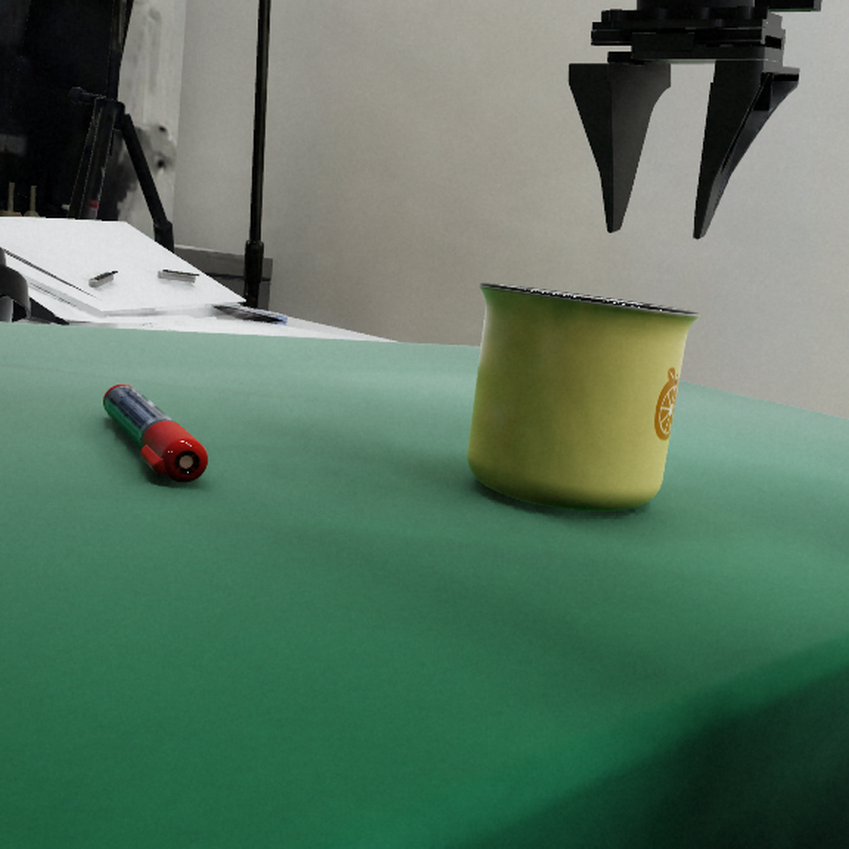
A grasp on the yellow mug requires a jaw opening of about 84mm.
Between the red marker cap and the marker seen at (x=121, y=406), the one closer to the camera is the red marker cap.
